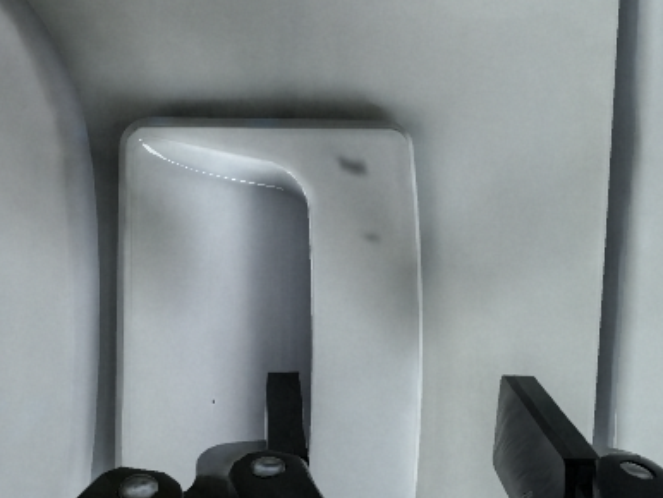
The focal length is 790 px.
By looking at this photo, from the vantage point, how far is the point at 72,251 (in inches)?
6.53

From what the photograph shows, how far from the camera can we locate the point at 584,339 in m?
0.194

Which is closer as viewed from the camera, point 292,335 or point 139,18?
point 139,18

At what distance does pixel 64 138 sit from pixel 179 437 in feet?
0.247

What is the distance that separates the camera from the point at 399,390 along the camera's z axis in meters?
0.184

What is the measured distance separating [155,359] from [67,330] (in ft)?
0.074

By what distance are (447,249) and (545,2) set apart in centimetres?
6.1

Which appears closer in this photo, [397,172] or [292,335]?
[397,172]

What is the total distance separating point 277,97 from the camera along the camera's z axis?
17.9 cm

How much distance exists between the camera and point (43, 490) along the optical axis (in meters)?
0.170

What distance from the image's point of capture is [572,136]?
7.42 inches

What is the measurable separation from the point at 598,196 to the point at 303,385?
86 millimetres

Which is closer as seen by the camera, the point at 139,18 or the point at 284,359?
the point at 139,18

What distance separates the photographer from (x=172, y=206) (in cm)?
18.0

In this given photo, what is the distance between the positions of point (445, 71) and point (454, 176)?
0.024 metres

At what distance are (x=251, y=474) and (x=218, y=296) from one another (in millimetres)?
78

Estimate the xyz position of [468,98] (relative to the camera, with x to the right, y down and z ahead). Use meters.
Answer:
(0.032, -0.035, 0.184)

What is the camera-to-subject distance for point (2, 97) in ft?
0.526

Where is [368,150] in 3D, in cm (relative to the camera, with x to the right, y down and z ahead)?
(0.8, -2.2, 17.7)

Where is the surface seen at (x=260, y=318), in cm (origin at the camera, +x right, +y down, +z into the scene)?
(-1.8, 1.7, 19.8)

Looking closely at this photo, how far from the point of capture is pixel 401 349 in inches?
7.21
